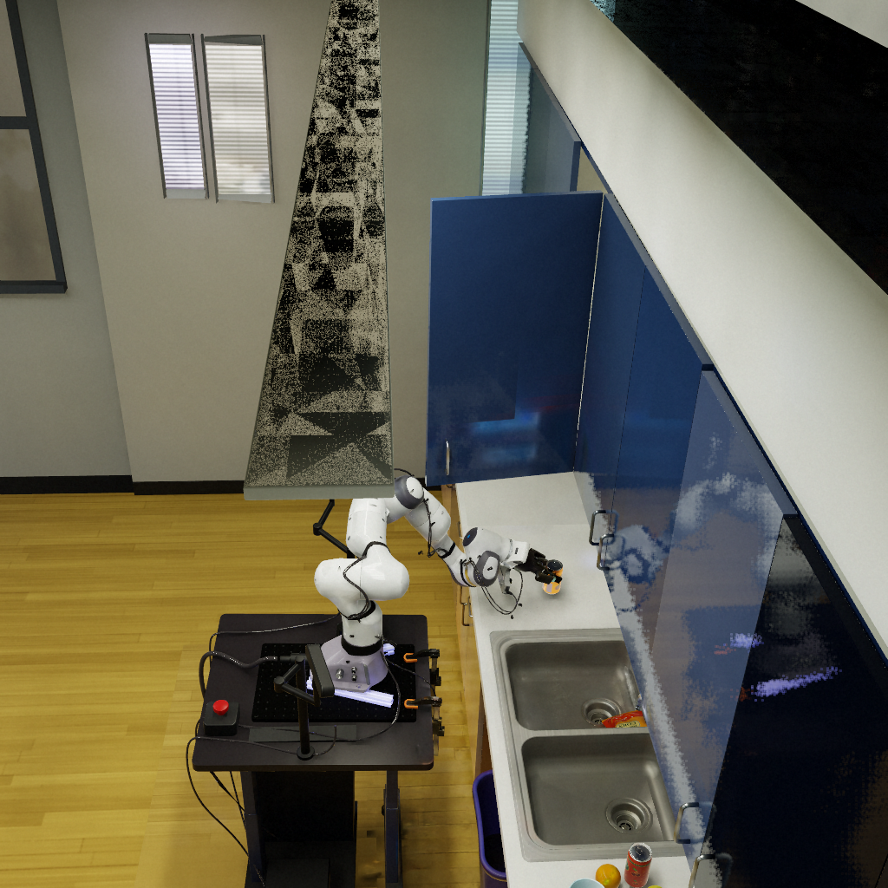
the cupboard door at (487, 408) distance to camera ... 288 cm
width of the cupboard door at (487, 408) in scene ... 44 cm
spatial distance the cupboard door at (487, 408) to the red drink can at (634, 872) ... 122 cm
